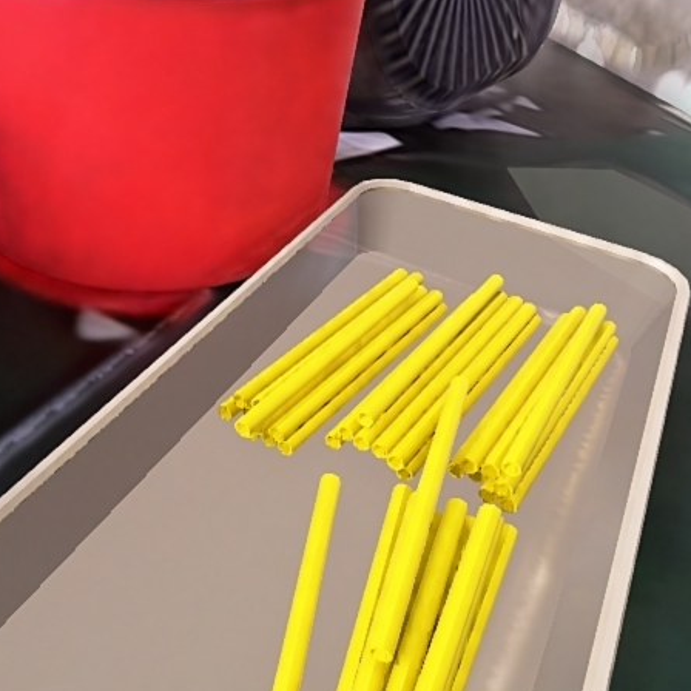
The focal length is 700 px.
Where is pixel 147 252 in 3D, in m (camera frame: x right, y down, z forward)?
(-0.045, -0.020, 0.152)

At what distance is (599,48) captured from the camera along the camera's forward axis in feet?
1.159

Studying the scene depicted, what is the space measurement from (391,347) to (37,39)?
0.089m

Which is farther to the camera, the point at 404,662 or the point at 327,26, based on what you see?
the point at 327,26

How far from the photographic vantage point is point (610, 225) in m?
0.224

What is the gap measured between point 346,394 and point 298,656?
0.055 metres

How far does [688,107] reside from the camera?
31.3cm

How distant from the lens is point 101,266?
0.153m

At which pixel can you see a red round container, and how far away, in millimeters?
(80, 162), 138 millimeters

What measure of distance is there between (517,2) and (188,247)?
18.1 cm

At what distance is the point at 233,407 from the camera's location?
12.8cm

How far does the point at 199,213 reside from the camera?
0.494 feet

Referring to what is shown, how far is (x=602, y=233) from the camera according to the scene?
0.219 m

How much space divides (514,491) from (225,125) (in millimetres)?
88

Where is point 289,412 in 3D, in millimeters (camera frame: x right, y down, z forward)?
(-11, 13, 125)

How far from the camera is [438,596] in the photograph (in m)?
0.101
